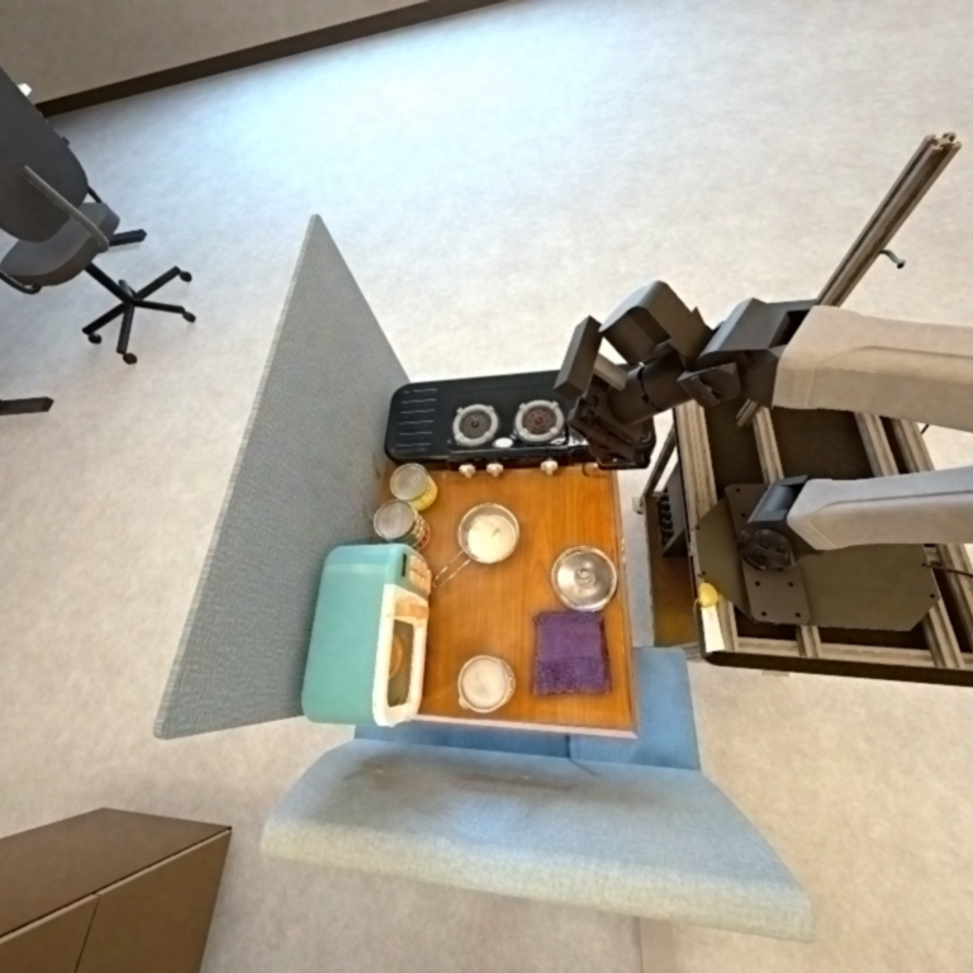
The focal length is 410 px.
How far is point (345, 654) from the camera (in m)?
0.495
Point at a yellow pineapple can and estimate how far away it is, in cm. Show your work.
Pixel: (402, 483)
Endpoints: (396, 468), (431, 504)
Size in the image = sqrt((431 - 396)^2 + (504 - 468)^2) = 50 px
Actual size ≈ 8.6 cm
Distance from the camera = focal length * actual size / size in the image = 410 * 8.6 / 50 = 70.5 cm
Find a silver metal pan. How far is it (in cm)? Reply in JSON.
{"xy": [483, 541], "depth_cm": 67.9}
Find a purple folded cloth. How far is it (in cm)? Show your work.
Pixel: (569, 664)
Endpoints: (536, 653), (608, 653)
Size in the image = 608 - 536 = 72 px
Actual size ≈ 10.0 cm
Distance from the camera = focal length * actual size / size in the image = 410 * 10.0 / 72 = 56.9 cm
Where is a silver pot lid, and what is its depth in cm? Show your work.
Pixel: (584, 587)
Endpoints: (551, 578), (618, 578)
Size in the image = 618 - 551 = 67 px
Actual size ≈ 9.9 cm
Distance from the camera = focal length * actual size / size in the image = 410 * 9.9 / 67 = 60.6 cm
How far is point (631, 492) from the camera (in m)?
1.379
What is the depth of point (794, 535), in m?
0.459
